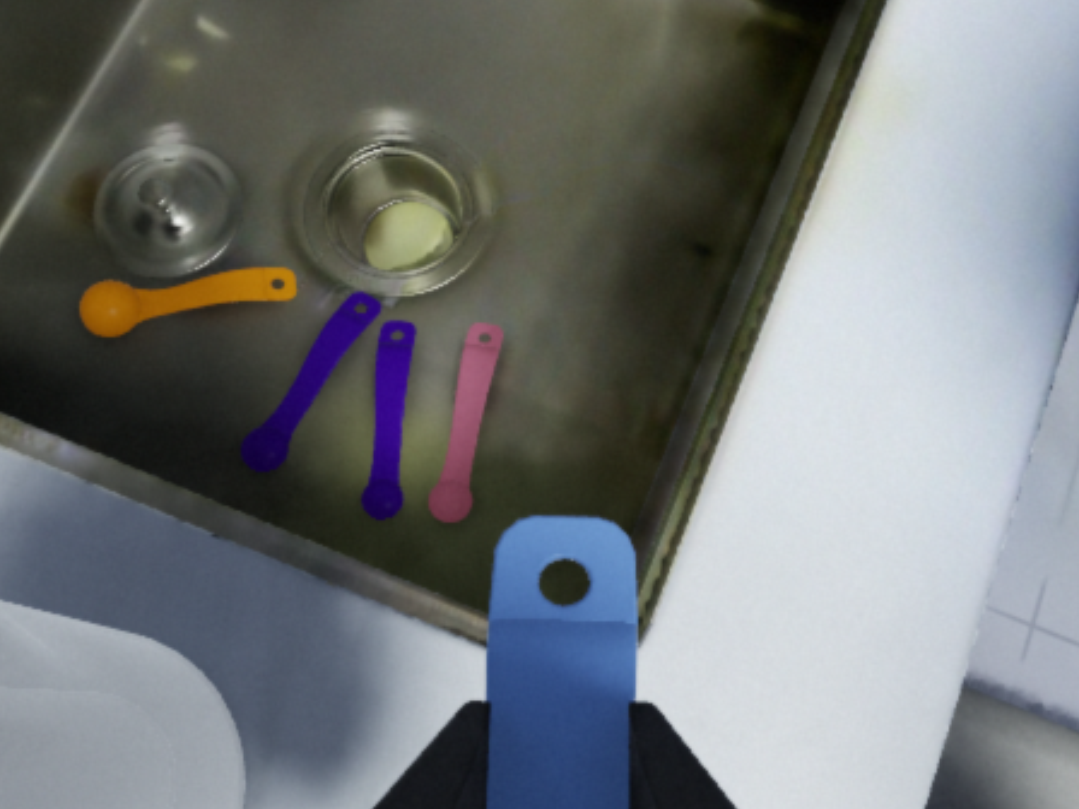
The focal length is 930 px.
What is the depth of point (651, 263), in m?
0.50
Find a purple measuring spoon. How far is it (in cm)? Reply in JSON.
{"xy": [266, 446], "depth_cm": 46.1}
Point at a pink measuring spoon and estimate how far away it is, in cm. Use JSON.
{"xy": [453, 477], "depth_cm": 46.6}
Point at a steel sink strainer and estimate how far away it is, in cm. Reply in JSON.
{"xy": [155, 229], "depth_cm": 48.5}
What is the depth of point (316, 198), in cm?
49.7
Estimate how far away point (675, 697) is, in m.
0.24
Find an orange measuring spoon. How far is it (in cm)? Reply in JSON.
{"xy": [111, 299], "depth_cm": 46.8}
